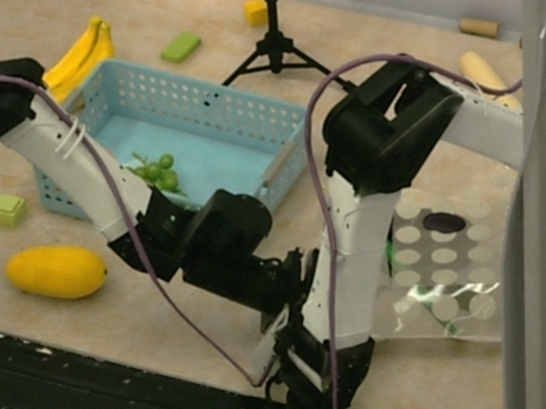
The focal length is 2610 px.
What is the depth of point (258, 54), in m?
3.324
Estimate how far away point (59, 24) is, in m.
3.489
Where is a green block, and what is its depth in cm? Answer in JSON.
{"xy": [176, 54], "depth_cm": 340.1}
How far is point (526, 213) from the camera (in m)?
2.149
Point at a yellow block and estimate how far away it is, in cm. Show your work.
Position in the image: (259, 13)
Opposite edges: (252, 0), (259, 25)
Size in the image = √((259 − 252)² + (25 − 0)²) = 26 px
Physical size ≈ 3.5 cm
Depth = focal length × physical size / size in the image = 2610 × 3.5 / 26 = 351.3 cm
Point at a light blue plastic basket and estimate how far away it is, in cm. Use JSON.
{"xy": [248, 159], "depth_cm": 323.5}
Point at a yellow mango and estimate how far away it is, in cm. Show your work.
Position in the image: (72, 270)
Opposite edges: (5, 271), (108, 271)
Size in the image = 108 − 5 = 103 px
Physical size ≈ 12.2 cm
Depth = focal length × physical size / size in the image = 2610 × 12.2 / 103 = 309.1 cm
